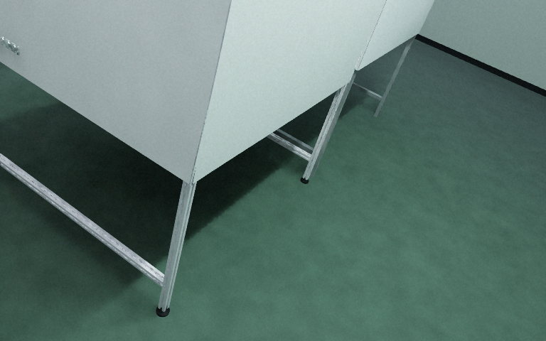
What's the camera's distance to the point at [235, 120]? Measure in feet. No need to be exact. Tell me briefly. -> The point at [235, 120] sits about 4 feet away.
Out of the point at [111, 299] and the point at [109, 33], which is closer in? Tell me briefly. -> Closer: the point at [109, 33]
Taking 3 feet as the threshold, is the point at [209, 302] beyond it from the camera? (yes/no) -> yes
